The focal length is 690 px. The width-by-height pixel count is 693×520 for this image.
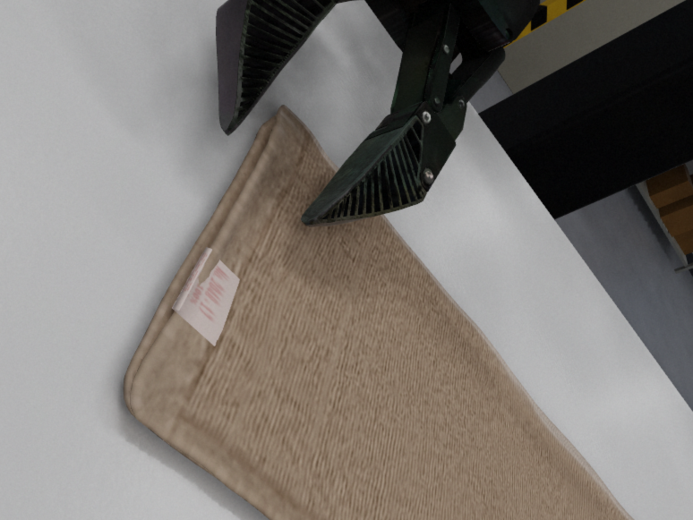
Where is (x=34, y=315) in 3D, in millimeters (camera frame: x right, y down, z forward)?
(-80, 14, 181)

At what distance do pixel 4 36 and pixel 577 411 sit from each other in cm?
39.6

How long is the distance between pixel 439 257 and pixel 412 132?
114 mm

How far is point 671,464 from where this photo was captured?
1.927 ft

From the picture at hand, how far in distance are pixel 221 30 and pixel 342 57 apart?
0.136 meters

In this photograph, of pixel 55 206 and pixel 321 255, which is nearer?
pixel 55 206

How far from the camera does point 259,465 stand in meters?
0.213

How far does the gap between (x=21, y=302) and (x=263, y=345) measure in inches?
3.14

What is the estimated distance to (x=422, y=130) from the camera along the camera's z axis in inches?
11.09

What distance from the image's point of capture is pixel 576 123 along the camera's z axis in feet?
3.092

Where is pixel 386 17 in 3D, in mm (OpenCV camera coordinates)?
(19, -115, 325)

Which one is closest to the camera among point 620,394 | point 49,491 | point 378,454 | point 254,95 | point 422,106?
point 49,491

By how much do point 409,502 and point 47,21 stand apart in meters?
0.211

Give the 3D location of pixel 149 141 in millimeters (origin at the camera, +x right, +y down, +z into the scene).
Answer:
(-66, -40, 236)

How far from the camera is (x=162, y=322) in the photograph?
0.678 ft

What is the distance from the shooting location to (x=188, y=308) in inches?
8.41

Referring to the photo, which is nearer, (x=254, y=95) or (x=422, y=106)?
(x=254, y=95)

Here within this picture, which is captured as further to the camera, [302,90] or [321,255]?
[302,90]

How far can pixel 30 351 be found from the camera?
6.94 inches

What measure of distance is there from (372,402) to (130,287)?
10.9cm

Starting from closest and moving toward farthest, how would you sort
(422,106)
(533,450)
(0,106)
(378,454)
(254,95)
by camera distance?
(0,106) < (254,95) < (378,454) < (422,106) < (533,450)

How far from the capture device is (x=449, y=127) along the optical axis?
29.3cm

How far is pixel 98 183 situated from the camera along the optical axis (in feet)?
0.697
